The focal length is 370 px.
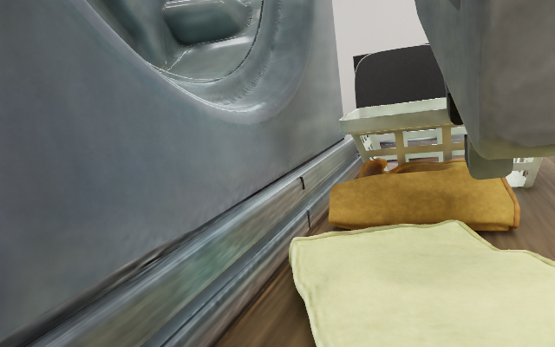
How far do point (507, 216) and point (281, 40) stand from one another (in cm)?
19.3

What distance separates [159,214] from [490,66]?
108mm

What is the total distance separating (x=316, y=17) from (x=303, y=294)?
228 mm

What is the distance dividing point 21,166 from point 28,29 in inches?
1.32

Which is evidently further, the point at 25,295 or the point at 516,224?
the point at 516,224

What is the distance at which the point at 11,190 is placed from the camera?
8.4 cm

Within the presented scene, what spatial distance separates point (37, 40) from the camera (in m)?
0.09

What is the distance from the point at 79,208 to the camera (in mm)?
99

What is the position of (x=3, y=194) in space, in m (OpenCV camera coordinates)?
(-0.062, 0.005, 0.082)

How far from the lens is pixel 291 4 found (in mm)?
290

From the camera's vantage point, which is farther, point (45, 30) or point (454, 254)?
point (454, 254)

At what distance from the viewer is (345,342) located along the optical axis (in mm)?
118

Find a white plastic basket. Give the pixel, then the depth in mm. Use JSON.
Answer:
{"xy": [430, 114], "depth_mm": 249}

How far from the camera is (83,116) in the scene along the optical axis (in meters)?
0.10

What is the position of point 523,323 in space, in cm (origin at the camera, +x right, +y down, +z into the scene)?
(7.4, 4.5, 11.0)

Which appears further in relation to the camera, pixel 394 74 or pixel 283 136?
pixel 394 74

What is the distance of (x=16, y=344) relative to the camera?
3.29 inches

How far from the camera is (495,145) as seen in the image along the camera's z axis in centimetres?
9.9
